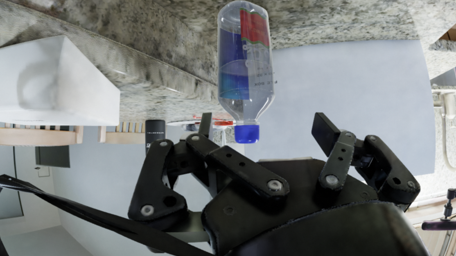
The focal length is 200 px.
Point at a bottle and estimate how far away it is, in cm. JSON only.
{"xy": [240, 24], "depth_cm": 20.9}
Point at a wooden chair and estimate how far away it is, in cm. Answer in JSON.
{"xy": [21, 136], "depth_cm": 40.1}
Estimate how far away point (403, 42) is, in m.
0.252
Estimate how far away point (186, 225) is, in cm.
6.8
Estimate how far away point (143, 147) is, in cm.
141.5
